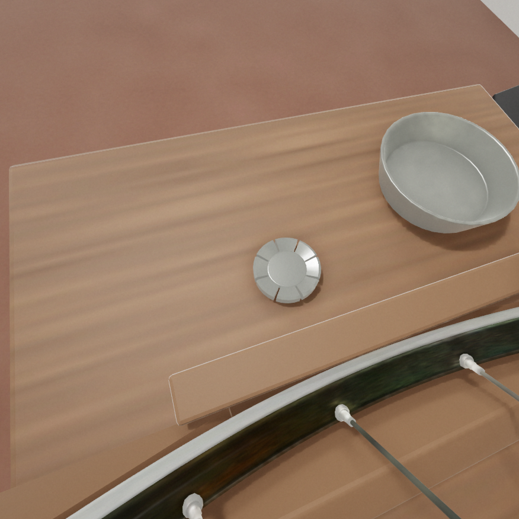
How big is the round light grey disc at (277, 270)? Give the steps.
Physical span: about 4.0 cm
Edges: (253, 270), (321, 270)
Span in pixels = 321 - 253 = 68 px
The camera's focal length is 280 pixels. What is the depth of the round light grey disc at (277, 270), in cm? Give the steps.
Distance = focal length * physical span / span in pixels = 280 * 4.0 / 68 = 16.5 cm
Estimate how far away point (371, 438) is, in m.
0.10
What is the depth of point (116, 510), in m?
0.09
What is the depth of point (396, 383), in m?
0.13
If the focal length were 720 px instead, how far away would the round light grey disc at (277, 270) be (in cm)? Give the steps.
Distance = focal length * physical span / span in pixels = 720 * 4.0 / 68 = 42.4 cm
